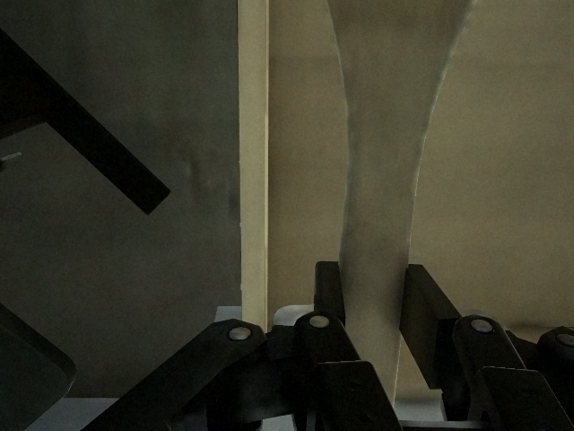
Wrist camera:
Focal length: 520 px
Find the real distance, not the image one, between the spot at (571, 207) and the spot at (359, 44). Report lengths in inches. Approx. 12.1 inches
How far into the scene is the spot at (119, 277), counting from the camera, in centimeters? Approx. 122.9 centimeters
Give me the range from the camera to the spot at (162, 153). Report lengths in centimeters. Approx. 113.1 centimeters
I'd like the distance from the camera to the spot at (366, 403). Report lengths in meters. Approx. 0.090 meters
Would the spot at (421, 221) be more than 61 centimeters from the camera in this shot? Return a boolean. False
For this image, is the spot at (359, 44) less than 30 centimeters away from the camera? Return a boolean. True
